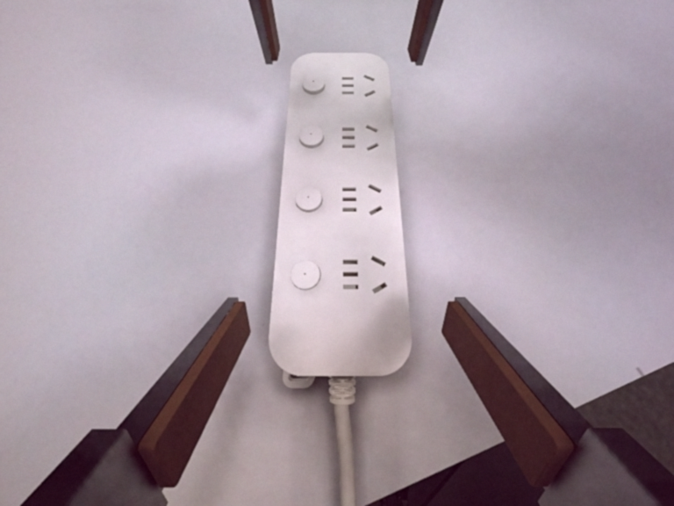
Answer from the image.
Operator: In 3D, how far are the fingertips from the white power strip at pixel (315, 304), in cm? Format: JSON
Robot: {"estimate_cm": 2.8}
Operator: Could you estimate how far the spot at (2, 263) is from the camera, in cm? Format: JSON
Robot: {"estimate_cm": 14.8}
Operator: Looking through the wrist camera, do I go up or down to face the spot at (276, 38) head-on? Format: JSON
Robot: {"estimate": "up"}
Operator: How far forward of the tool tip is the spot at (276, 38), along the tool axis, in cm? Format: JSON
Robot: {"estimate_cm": 9.0}
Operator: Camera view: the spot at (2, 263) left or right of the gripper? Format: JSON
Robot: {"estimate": "left"}
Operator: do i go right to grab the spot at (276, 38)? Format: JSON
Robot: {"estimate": false}
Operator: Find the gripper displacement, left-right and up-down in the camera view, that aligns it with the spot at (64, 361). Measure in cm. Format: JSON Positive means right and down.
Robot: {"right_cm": -16.0, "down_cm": 5.2}
